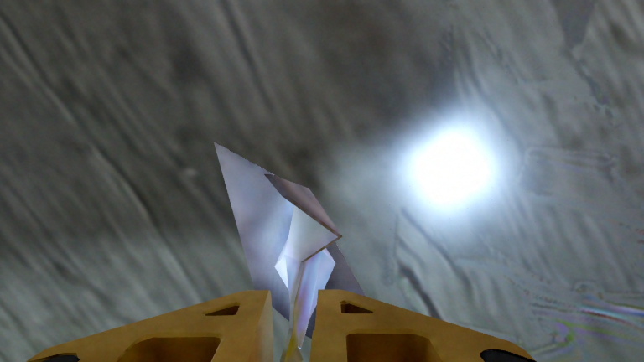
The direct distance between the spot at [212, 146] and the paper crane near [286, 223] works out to 86 millimeters.
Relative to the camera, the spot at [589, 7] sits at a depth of 164 millimeters.
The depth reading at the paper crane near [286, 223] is 101 millimeters.
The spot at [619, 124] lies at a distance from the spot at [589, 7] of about 42 millimeters.
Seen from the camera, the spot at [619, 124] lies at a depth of 173 millimeters.
